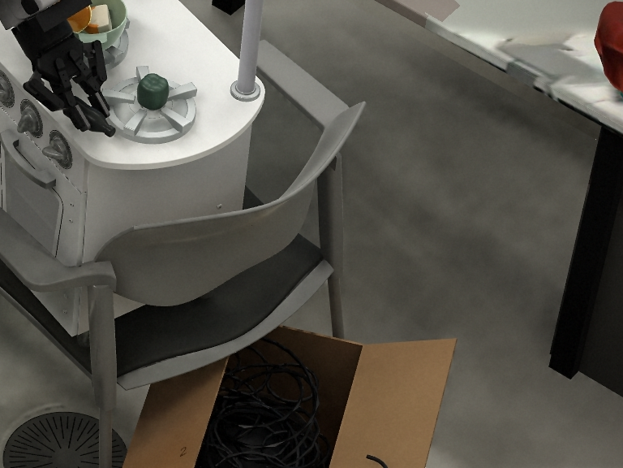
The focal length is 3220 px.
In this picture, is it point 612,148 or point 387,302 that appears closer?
point 612,148

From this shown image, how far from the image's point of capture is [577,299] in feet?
17.642

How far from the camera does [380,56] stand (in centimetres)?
603.0

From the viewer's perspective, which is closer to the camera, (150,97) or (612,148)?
(150,97)

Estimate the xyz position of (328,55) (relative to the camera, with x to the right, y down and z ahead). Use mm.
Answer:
(31, -333, 6017)

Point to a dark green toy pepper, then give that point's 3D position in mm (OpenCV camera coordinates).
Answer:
(148, 95), at (-228, -194, 4513)

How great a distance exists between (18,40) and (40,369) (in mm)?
1062

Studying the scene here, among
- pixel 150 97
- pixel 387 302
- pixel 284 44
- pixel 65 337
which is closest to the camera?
pixel 150 97

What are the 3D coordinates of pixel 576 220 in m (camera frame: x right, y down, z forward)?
(0.475, -0.024, 5.775)

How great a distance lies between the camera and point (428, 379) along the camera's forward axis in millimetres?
4961

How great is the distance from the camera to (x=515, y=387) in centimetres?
547.5

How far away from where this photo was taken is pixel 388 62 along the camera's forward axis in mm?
6020

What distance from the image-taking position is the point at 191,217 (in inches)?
187.23

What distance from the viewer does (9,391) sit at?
210.70 inches

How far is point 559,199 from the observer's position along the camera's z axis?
5808 millimetres

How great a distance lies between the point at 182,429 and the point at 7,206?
0.423 metres

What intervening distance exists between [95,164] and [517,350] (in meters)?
1.269

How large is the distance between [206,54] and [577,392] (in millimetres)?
1147
